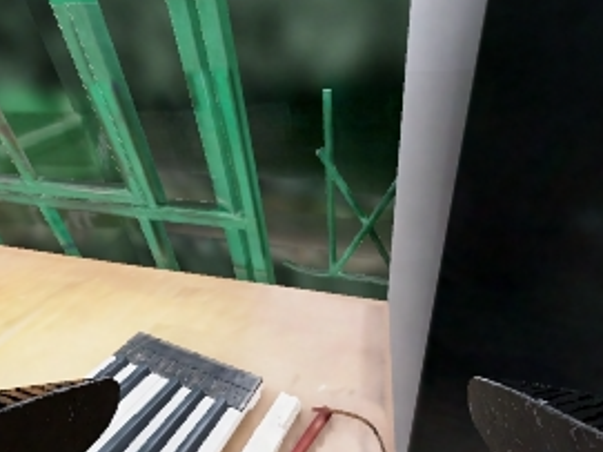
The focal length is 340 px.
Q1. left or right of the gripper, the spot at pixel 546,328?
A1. The spot at pixel 546,328? right.

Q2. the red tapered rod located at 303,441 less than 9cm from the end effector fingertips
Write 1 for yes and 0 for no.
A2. 0

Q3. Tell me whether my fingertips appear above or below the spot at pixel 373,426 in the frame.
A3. In the frame, the fingertips are above the spot at pixel 373,426.

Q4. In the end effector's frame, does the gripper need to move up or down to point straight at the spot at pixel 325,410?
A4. The gripper should go down.

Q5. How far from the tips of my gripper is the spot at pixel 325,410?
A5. 22.6cm from the fingertips.

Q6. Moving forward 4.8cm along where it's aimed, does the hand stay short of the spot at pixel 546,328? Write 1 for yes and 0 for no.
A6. 0

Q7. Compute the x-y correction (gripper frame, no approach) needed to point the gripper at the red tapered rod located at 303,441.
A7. You'd move 0.9cm to the left and 12.7cm down.

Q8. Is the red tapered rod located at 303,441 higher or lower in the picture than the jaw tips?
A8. In the picture, the red tapered rod located at 303,441 appears lower than the jaw tips.

